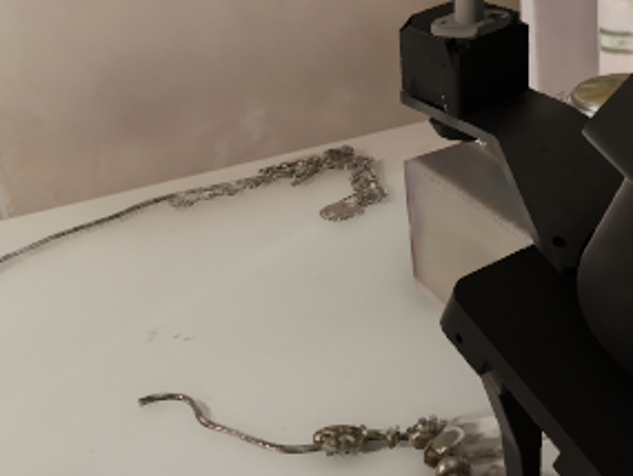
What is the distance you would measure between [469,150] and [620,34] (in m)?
0.174

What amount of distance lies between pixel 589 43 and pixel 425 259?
8.52 inches

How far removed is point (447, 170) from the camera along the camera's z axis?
1.595 feet

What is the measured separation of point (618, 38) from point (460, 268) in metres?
0.211

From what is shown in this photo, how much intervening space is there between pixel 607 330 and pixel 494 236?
14.9 centimetres

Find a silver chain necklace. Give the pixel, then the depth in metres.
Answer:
[327,156], 0.647 metres

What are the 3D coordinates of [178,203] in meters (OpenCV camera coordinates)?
(-0.067, -0.017, 0.626)

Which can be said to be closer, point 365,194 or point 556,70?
point 365,194

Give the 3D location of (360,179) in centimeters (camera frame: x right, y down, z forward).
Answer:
(2.0, -2.7, 61.9)

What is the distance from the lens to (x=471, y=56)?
0.341 m

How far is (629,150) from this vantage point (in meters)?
0.262

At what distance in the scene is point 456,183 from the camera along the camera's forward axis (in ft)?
1.558

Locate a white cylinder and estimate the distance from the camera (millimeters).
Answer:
(616, 47), 642 millimeters

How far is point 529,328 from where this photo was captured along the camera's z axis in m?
0.304

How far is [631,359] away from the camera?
11.74 inches

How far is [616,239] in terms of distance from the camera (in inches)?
11.54

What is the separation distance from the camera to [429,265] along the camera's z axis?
504 millimetres
